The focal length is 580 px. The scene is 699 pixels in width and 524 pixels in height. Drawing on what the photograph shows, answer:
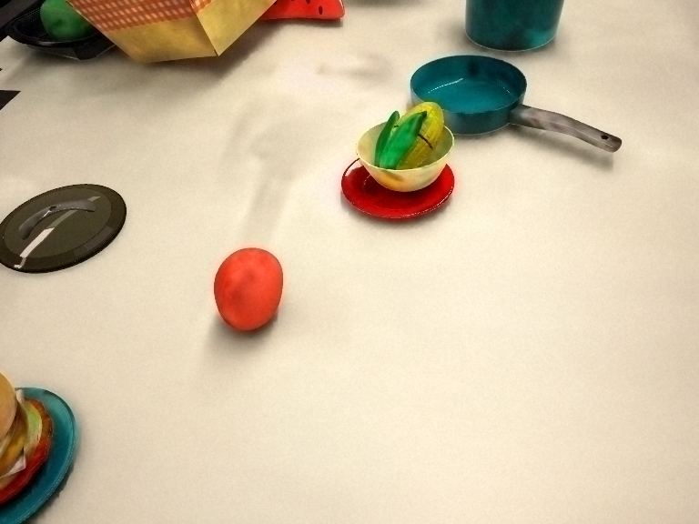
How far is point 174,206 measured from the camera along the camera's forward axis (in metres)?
0.518

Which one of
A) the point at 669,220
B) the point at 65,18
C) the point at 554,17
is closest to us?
the point at 669,220

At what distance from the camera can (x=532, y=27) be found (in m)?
0.644

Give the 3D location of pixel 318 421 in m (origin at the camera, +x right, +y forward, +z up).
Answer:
(-0.019, 0.359, -0.098)

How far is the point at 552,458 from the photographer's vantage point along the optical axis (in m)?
0.333

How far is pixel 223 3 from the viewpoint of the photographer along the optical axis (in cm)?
63.0

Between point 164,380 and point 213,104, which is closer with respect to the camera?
point 164,380

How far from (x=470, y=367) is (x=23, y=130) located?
537 mm

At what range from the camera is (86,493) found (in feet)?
1.106

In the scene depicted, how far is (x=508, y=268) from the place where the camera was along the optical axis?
1.435ft

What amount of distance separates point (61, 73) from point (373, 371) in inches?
22.91

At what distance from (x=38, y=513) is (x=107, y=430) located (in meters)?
0.056

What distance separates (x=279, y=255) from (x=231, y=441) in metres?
0.160

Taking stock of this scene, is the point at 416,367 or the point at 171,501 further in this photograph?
the point at 416,367

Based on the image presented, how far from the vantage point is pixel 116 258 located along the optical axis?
0.475 meters

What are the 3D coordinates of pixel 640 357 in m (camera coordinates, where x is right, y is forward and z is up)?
(0.187, 0.376, -0.061)

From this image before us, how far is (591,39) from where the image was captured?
2.237 ft
